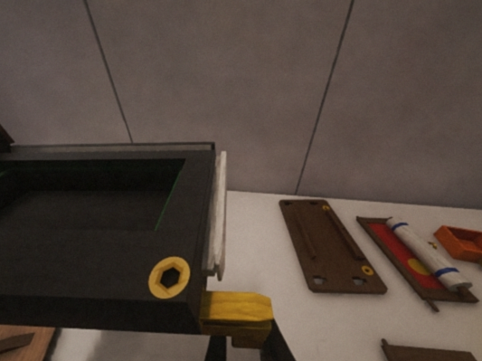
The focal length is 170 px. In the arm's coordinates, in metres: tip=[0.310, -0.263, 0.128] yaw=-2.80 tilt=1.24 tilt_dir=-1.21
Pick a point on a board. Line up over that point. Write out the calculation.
Board: pixel (322, 258)
Spot straight below the gripper: below the image
Offset right in the image ≈ 0.148 m
Offset up in the image ≈ 0.129 m
Image right, in the arm's axes = (cos(yaw), sin(yaw)) = (cos(-2.80), sin(-2.80)) = (-0.942, -0.335)
Image up, in the arm's axes = (-sin(yaw), cos(yaw)) = (0.335, -0.942)
Move = offset right · image right + offset up · image up = 0.148 · (-0.942, -0.335) + 0.129 · (0.335, -0.942) = (-0.096, -0.171) m
New position = tip + move = (0.310, -0.263) + (-0.096, -0.171) = (0.214, -0.434) m
Distance to move = √((-0.096)² + (-0.171)²) = 0.196 m
Lined up already (within 0.02 m)? 0.196 ≥ 0.02, so no
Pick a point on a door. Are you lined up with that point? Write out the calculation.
Door: pixel (431, 284)
Spot straight below the gripper: below the image
Offset right in the image ≈ 0.282 m
Offset up in the image ≈ 0.088 m
Image right, in the arm's axes = (cos(yaw), sin(yaw)) = (cos(-2.80), sin(-2.80)) = (-0.942, -0.335)
Image up, in the arm's axes = (-sin(yaw), cos(yaw)) = (0.335, -0.942)
Move = offset right · image right + offset up · image up = 0.282 · (-0.942, -0.335) + 0.088 · (0.335, -0.942) = (-0.236, -0.177) m
New position = tip + move = (0.310, -0.263) + (-0.236, -0.177) = (0.074, -0.440) m
Distance to move = √((-0.236)² + (-0.177)²) = 0.295 m
Lined up (within 0.02 m)? 0.295 ≥ 0.02, so no
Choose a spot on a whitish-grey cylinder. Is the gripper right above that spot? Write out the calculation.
Whitish-grey cylinder: pixel (437, 261)
Spot straight below the gripper: below the image
Offset right in the image ≈ 0.295 m
Offset up in the image ≈ 0.108 m
Image right, in the arm's axes = (cos(yaw), sin(yaw)) = (cos(-2.80), sin(-2.80)) = (-0.942, -0.335)
Image up, in the arm's axes = (-sin(yaw), cos(yaw)) = (0.335, -0.942)
Move = offset right · image right + offset up · image up = 0.295 · (-0.942, -0.335) + 0.108 · (0.335, -0.942) = (-0.242, -0.201) m
New position = tip + move = (0.310, -0.263) + (-0.242, -0.201) = (0.068, -0.464) m
Distance to move = √((-0.242)² + (-0.201)²) = 0.315 m
Lined up (within 0.02 m)? 0.315 ≥ 0.02, so no
